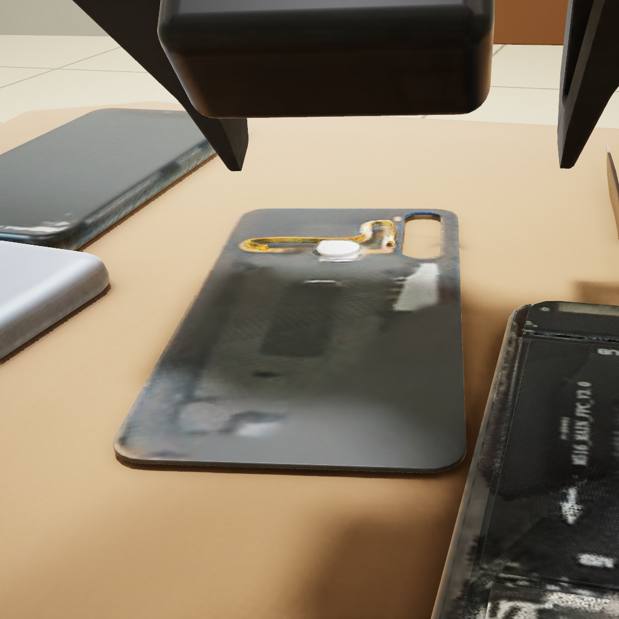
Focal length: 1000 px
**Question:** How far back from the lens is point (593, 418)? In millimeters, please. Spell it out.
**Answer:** One hundred ninety-six millimetres

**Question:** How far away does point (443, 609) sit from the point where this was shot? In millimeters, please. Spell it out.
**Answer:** One hundred forty-seven millimetres

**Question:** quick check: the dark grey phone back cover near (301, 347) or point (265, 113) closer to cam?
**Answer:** Point (265, 113)

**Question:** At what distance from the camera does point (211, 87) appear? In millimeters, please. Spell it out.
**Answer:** One hundred thirty-two millimetres

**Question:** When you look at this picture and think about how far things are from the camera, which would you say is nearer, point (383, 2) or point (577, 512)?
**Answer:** Point (383, 2)

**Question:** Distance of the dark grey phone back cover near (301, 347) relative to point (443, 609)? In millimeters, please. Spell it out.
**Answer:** One hundred three millimetres

